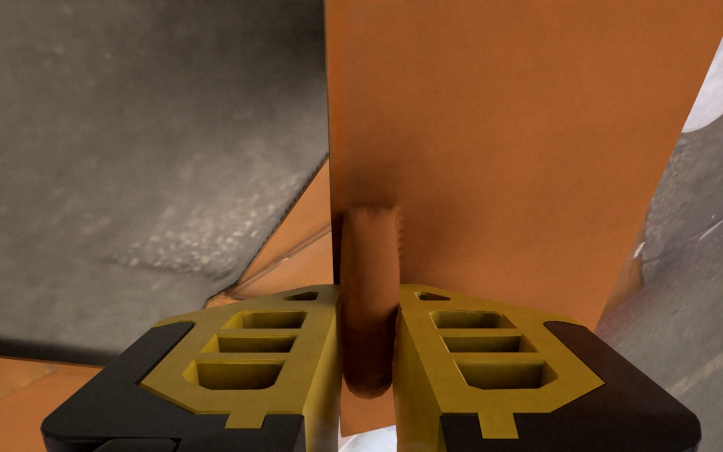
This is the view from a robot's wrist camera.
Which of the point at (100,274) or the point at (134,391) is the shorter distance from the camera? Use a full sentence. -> For the point at (100,274) versus the point at (134,391), closer to the camera is the point at (134,391).
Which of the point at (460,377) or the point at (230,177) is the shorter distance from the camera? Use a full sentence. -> For the point at (460,377) versus the point at (230,177), closer to the camera is the point at (460,377).
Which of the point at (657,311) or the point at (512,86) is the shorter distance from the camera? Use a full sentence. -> For the point at (657,311) versus the point at (512,86), closer to the camera is the point at (512,86).
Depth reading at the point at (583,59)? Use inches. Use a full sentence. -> The range from the camera to the point at (583,59) is 4.1 inches.
